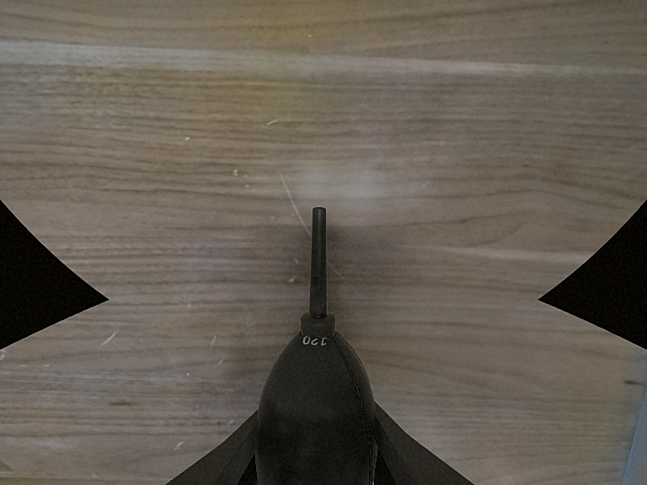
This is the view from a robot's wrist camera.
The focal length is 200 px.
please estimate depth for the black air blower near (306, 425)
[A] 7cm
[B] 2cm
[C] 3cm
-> A
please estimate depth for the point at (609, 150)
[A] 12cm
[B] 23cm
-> A
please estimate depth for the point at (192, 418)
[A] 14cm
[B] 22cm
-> A
